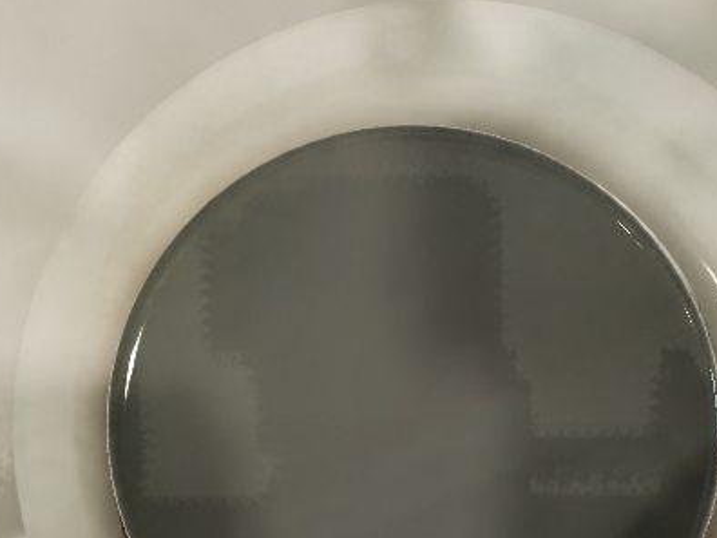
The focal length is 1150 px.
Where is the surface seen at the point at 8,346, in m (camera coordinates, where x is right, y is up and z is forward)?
(-0.044, -0.010, 0.144)

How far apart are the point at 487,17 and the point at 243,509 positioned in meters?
0.069

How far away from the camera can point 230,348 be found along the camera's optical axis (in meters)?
0.124

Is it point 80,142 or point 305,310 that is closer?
point 305,310

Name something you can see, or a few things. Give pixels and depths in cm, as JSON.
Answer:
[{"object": "burner cap", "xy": [314, 435], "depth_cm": 12.4}]

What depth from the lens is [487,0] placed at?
0.150 m

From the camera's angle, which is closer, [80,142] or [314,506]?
[314,506]

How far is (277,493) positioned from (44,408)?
1.34 inches

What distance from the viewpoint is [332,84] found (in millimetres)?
141

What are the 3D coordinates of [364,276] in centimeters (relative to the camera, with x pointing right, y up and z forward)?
(0.1, -0.1, 12.4)

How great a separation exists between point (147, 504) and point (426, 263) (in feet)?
0.131

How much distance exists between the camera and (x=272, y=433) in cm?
12.4

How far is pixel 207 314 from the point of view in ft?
0.408

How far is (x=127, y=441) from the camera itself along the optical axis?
0.408 feet

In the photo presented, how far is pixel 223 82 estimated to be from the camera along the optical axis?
0.146 meters

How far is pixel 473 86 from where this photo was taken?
0.460ft

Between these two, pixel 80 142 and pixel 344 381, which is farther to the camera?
pixel 80 142

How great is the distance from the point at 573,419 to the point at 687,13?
0.058m
